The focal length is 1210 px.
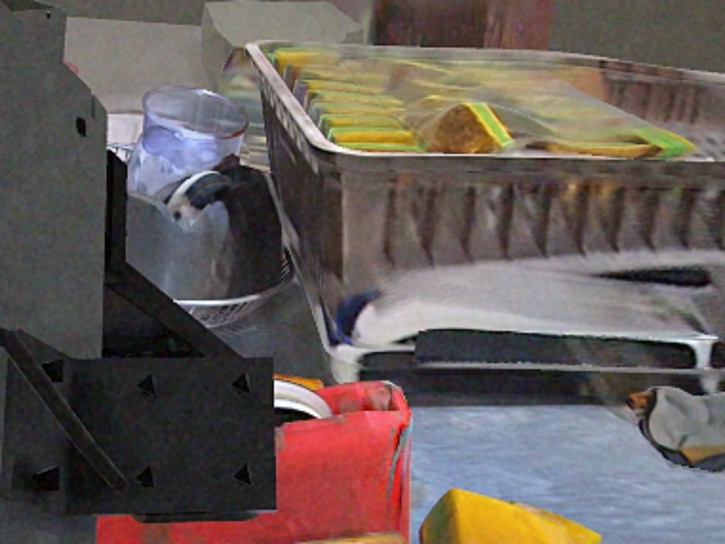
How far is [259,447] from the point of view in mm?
207

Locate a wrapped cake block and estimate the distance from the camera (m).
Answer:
(482, 543), 0.606 m

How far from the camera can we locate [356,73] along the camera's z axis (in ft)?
3.888

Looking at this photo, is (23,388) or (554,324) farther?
(554,324)

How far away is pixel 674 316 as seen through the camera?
3.366 ft

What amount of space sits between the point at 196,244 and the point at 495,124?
0.283 meters

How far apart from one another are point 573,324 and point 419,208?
0.180m

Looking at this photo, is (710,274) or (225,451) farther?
(710,274)

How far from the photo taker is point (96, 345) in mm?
221

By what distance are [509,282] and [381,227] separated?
0.397 ft

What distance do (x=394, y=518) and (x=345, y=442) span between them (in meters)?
0.059

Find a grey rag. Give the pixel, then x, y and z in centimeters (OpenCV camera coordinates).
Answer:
(680, 415), at (25.9, 11.7, 98.8)

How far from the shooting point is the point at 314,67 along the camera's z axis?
1184mm

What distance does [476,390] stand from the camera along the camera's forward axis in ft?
3.358

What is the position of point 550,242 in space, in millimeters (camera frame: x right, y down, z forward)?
(150, -23, 963)

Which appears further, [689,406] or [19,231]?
[689,406]

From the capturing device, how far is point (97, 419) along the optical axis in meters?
0.205

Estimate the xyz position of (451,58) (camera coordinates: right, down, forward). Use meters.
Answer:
(0.095, -0.227, 1.290)

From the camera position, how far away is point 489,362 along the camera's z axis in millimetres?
996
